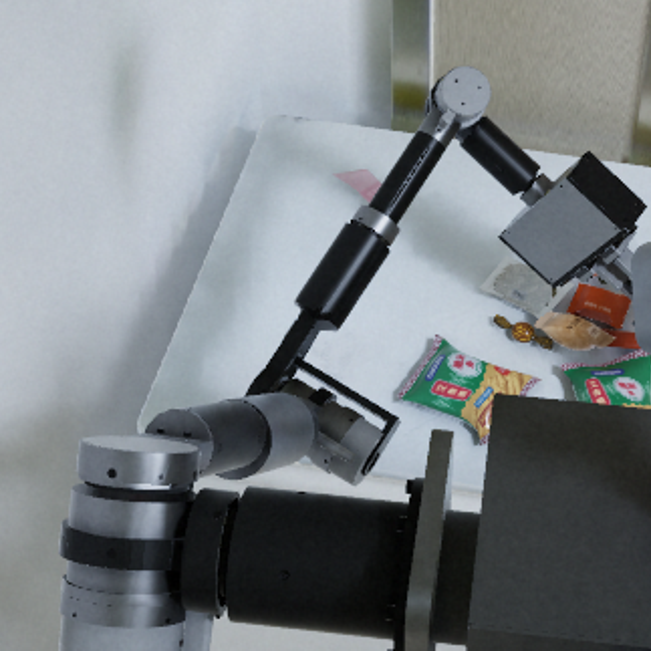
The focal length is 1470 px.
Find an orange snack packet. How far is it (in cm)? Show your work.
Pixel: (593, 299)
Edge pixels: (572, 296), (626, 313)
Size in pixels = √((626 - 572)² + (313 - 296)²) = 57 px
Real size ≈ 6.5 cm
Distance = focal length × real size / size in pixels = 1470 × 6.5 / 57 = 167.6 cm
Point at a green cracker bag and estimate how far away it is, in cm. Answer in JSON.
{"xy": [458, 381], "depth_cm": 158.4}
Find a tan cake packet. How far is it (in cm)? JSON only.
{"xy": [575, 331], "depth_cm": 162.3}
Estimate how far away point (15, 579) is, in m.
1.598
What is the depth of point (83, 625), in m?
0.984
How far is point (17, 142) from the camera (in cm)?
140.1
